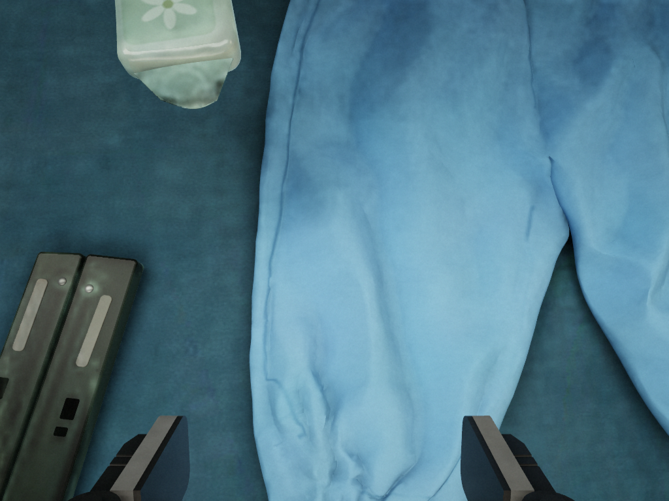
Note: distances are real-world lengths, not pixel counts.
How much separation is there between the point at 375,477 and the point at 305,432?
4.4cm

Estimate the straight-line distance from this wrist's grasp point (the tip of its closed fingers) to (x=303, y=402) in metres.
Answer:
0.157

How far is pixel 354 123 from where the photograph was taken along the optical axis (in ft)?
1.228

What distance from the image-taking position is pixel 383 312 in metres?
0.326

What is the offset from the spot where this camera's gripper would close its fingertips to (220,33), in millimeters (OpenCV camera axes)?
(-48, -152, 86)

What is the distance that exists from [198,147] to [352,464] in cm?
22.7

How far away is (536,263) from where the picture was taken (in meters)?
0.337

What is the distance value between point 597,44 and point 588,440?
0.259 m

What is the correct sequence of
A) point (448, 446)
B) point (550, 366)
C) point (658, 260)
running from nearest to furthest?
point (448, 446), point (658, 260), point (550, 366)

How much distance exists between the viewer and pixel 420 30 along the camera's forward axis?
0.364 metres

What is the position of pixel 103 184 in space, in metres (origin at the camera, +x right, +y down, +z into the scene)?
(-0.155, -0.044, 0.371)

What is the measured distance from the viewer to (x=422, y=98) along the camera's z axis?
36.1cm

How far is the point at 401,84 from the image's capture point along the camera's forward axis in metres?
0.363

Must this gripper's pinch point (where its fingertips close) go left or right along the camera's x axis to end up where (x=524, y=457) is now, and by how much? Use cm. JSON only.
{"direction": "right", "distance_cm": 5.0}

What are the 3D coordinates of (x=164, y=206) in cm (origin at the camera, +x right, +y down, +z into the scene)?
(-11.3, -2.9, 36.7)

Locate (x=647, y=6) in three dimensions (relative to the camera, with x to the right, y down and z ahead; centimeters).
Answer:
(22.2, -17.3, 39.2)

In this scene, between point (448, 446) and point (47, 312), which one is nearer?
point (448, 446)

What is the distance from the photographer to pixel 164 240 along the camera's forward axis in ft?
1.185

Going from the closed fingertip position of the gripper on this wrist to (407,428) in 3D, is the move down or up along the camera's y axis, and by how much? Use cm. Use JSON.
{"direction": "down", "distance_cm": 4.3}

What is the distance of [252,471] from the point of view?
0.326m

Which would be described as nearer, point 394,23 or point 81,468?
point 81,468

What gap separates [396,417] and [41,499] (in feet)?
0.662

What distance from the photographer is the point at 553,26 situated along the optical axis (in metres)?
0.384

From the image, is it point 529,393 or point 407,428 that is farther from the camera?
point 529,393

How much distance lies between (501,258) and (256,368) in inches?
6.39

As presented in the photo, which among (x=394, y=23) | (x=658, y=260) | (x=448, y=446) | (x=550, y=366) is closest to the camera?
(x=448, y=446)
